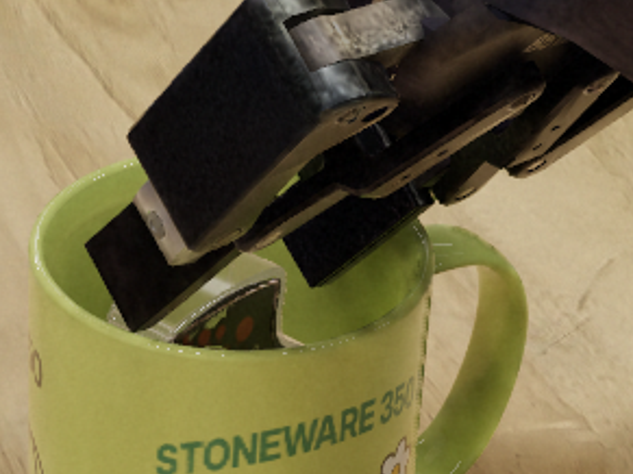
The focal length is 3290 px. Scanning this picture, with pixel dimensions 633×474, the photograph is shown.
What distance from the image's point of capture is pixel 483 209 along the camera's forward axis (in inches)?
35.46

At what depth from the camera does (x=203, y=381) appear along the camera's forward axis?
0.660 meters

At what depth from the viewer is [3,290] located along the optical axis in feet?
2.796

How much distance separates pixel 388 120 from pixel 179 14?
0.373 meters

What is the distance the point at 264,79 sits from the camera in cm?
58.5

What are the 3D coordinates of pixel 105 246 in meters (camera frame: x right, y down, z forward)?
(-0.042, 0.002, 0.664)

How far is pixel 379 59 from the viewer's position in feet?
1.945

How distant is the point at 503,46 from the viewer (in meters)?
0.603

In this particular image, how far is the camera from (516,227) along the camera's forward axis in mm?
894

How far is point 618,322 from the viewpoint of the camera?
0.854 meters

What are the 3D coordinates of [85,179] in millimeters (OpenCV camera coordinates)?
(-50, -12, 712)

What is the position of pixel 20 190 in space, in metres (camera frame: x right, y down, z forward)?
(-0.080, -0.013, 0.896)

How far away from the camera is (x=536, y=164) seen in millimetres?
697
